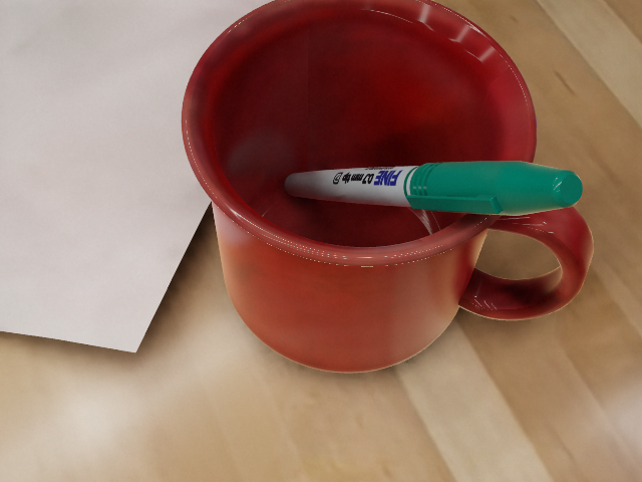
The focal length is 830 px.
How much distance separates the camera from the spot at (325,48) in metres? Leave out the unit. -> 0.241
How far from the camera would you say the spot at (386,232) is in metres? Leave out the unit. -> 0.282
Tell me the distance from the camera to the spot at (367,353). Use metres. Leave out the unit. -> 0.242
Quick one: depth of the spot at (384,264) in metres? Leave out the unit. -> 0.187
